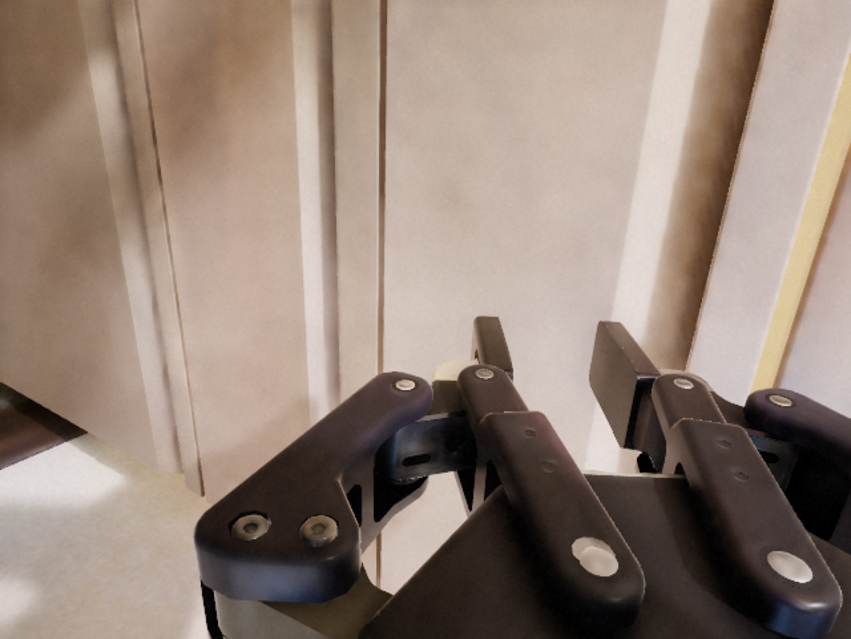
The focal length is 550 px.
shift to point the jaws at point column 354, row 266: 2.7 in to the left, 0.1 in up
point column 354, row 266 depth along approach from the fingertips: 3.0 in
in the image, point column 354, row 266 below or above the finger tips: above
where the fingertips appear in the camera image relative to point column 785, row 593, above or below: above
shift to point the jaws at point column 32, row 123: 11.3 in to the left, 2.2 in up
